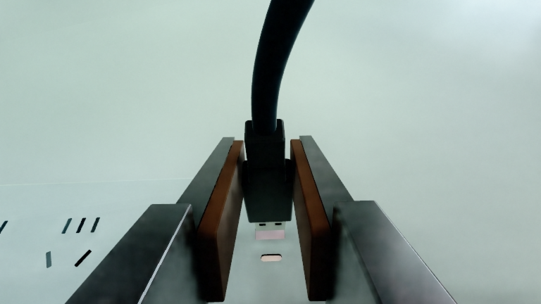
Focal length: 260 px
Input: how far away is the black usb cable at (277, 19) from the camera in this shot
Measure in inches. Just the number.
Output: 1.5
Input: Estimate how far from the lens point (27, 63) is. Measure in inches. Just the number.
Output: 8.2
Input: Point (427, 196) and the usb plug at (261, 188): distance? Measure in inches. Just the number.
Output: 3.6
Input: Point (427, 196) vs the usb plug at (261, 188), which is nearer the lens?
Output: usb plug at (261, 188)
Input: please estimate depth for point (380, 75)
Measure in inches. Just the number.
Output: 7.3
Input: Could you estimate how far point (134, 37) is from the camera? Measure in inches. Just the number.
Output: 9.1
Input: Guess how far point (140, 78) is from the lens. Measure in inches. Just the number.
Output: 7.5
